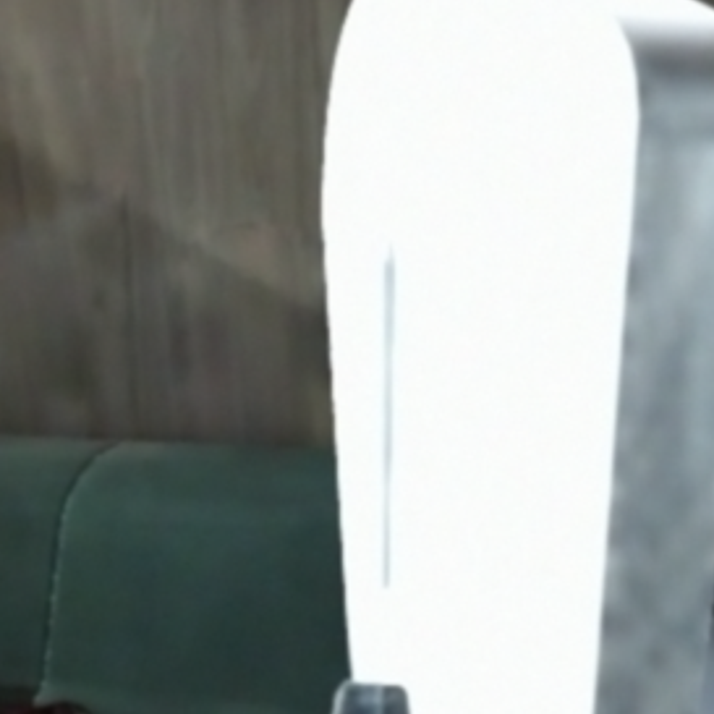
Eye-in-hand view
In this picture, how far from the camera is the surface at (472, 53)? 43 mm.
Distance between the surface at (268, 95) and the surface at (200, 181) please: 215 mm.
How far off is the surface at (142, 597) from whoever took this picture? 934 mm.
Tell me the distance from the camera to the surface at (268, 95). 922 mm.
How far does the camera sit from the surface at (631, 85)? 24 mm.
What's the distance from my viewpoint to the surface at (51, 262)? 1098 mm.
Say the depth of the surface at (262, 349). 1035 mm.
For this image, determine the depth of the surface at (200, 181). 987 mm.
